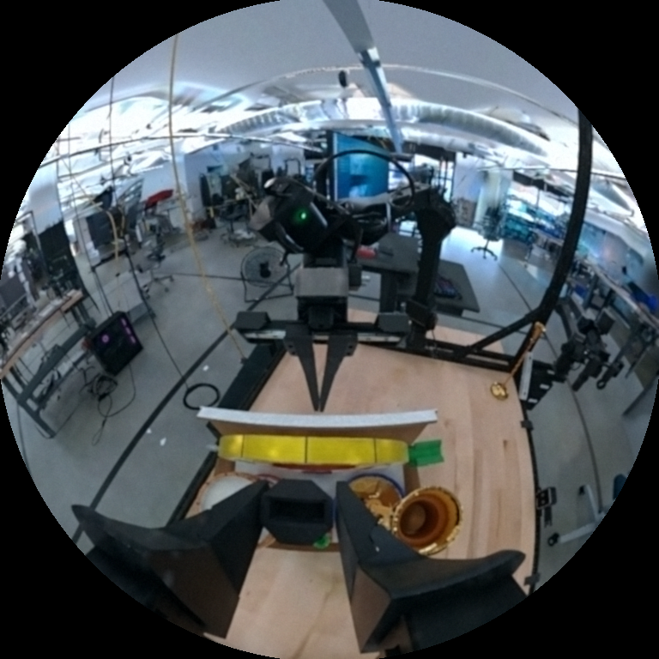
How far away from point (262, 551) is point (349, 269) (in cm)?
46.3

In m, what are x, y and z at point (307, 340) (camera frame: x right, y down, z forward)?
(-0.020, 0.010, 0.213)

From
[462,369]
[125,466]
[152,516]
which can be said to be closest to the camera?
[462,369]

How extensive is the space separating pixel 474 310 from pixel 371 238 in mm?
794

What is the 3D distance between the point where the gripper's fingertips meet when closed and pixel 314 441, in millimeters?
24

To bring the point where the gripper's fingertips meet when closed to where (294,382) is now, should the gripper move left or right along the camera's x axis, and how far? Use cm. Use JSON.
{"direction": "left", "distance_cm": 7.8}

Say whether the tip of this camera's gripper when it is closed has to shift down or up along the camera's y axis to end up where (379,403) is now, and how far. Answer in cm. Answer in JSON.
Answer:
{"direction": "down", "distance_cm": 10.8}

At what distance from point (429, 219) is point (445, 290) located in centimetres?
56.6

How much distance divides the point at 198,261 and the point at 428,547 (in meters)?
1.22

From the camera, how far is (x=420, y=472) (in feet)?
1.25

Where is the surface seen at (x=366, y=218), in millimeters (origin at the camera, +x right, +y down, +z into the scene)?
(43, -128, 241)

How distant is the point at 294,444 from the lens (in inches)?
3.60

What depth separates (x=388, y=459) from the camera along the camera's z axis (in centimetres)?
9.9

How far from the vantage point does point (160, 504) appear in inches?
31.49

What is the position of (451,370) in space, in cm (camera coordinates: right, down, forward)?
(36.0, 12.0, 60.3)

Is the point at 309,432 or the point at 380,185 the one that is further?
the point at 380,185

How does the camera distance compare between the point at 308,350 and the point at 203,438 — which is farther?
the point at 203,438

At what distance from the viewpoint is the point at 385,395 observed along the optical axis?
0.55m

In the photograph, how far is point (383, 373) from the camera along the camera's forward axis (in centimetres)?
60.1

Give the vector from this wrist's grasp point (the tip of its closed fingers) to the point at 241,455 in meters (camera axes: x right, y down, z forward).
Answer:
(-0.030, -0.010, 0.010)

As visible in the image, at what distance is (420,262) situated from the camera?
1.612 ft

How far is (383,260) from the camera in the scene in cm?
88.2

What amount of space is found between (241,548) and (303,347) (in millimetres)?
178

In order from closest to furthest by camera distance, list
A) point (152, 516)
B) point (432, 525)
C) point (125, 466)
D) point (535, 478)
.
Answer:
1. point (432, 525)
2. point (535, 478)
3. point (152, 516)
4. point (125, 466)

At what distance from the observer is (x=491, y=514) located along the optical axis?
0.27 meters

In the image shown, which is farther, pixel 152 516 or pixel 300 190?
pixel 152 516

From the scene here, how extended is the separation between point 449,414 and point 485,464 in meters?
0.16
